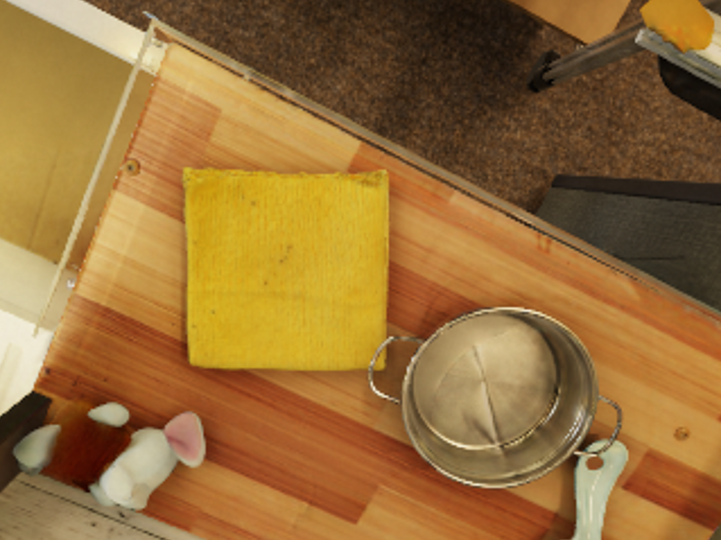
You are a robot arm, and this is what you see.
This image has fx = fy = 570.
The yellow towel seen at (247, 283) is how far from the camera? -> About 28.8 centimeters
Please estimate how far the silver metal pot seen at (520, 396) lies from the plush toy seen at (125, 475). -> About 21.4 centimeters
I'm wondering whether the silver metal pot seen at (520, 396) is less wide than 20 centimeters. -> Yes
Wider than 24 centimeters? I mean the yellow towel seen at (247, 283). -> No
